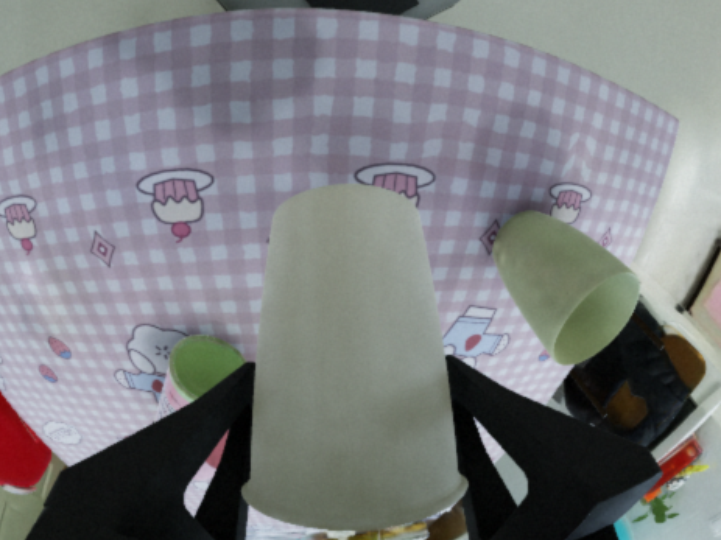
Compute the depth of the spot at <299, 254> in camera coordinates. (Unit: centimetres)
9.1
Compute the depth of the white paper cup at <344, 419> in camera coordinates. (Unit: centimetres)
7.0
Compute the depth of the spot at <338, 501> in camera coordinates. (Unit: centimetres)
6.2
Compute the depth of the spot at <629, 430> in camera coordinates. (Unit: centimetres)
72.5
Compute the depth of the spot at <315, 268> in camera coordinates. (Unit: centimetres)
8.7
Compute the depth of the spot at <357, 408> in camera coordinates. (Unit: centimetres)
7.1
